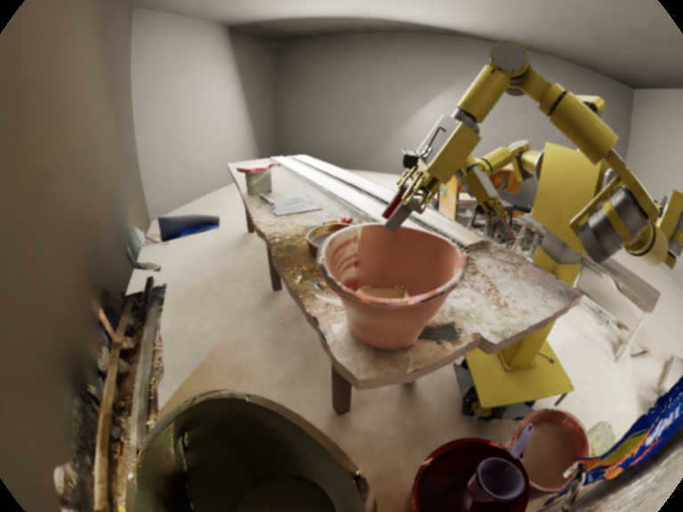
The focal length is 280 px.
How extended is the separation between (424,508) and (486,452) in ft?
0.811

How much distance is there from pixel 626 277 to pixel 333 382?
204.5 cm

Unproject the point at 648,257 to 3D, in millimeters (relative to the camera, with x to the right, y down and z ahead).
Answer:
(572, 2, 295)

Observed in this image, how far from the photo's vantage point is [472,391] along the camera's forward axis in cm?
119.2

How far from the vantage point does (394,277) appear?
637 mm

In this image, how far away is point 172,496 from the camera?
44.2 cm

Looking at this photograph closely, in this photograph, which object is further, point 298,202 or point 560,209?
point 298,202

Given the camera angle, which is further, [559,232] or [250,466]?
[250,466]

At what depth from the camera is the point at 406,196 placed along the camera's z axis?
43.0 centimetres

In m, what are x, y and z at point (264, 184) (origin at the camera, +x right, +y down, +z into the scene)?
(-0.411, -0.382, 1.429)

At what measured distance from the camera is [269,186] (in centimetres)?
145.9

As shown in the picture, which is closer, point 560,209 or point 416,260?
point 416,260

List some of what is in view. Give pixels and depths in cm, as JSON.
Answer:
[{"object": "plaster-smeared bucket", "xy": [360, 262], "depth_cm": 62.7}, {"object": "narrow molding strip", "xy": [365, 207], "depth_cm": 119.7}, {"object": "long thin brown strip", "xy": [107, 449], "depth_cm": 70.0}, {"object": "purple dipper", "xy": [488, 478], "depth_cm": 51.5}]

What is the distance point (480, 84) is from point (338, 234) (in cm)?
38.5

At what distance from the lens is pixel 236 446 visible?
29.03 inches

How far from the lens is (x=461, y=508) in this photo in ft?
1.502

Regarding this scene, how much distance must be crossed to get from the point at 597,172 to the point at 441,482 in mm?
940

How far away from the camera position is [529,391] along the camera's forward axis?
2.867 feet
